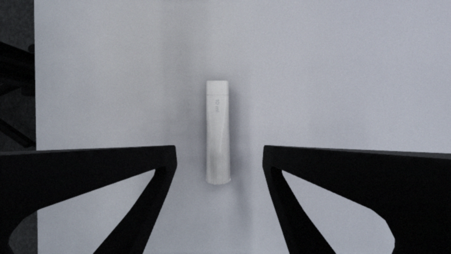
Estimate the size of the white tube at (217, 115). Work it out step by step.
Actual size ≈ 6.1 cm
Edge pixels: (217, 80), (218, 152)
Apparent size = √((218 − 217)² + (152 − 80)²) = 72 px
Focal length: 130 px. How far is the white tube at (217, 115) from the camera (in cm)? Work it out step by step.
Distance from the camera = focal length × actual size ÷ apparent size = 130 × 6.1 ÷ 72 = 11.0 cm
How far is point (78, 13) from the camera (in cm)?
13.1
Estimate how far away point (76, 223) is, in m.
0.13
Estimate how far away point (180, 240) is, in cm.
13.2
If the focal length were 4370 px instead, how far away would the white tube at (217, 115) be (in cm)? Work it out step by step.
Distance from the camera = focal length × actual size ÷ apparent size = 4370 × 6.1 ÷ 72 = 370.2 cm
